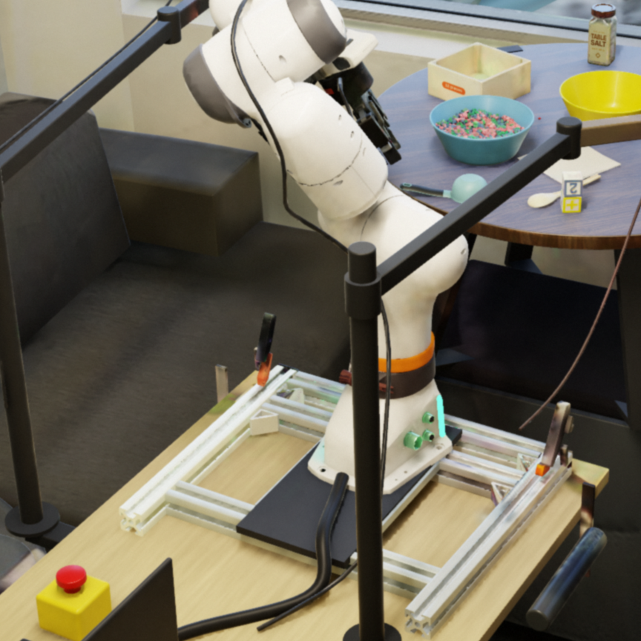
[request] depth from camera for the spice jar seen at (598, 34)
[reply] 335 cm
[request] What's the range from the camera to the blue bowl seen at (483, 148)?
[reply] 299 cm
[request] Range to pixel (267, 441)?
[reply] 276 cm
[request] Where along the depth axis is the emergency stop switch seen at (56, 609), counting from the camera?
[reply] 237 cm
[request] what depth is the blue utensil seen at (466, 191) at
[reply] 292 cm
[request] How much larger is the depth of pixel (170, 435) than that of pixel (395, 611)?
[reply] 111 cm
